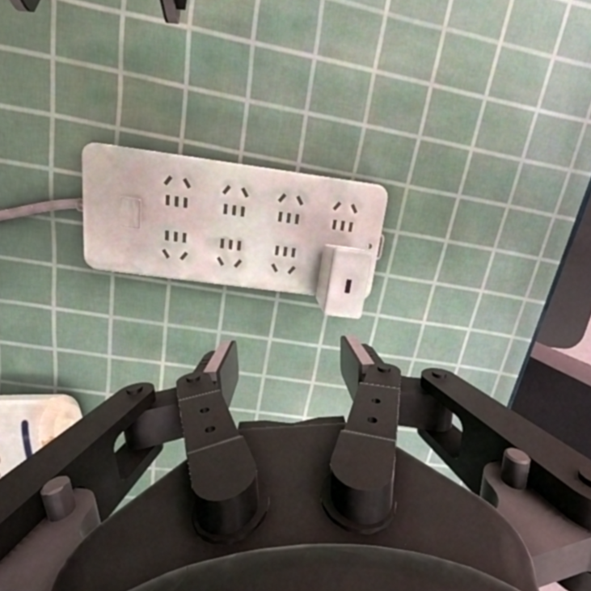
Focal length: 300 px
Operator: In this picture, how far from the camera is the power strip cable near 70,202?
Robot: About 23.1 centimetres from the camera.
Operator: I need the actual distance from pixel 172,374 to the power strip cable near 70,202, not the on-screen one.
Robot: Close to 16.4 centimetres.
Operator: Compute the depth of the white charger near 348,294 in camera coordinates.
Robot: Somewhere near 19.0 centimetres.
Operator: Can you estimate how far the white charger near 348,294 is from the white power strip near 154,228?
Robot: I get 15.2 centimetres.
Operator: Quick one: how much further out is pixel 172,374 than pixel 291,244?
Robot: Estimated 4.9 centimetres.
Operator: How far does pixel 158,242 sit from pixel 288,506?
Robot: They're about 21.3 centimetres apart.
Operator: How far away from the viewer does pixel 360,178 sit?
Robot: Roughly 25.2 centimetres.
